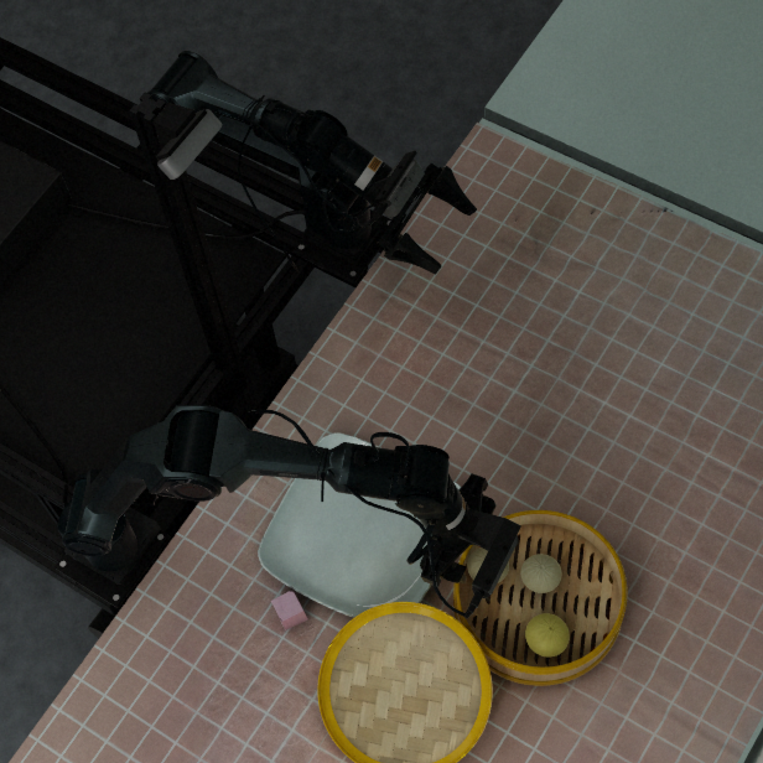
[INFO] viewer distance to the bamboo steamer lid (m): 1.73
[INFO] the bamboo steamer lid measured width (m): 0.22
[INFO] range the bamboo steamer basket seen at (x=588, y=540) to the bamboo steamer lid seen at (x=399, y=712) (m): 0.34
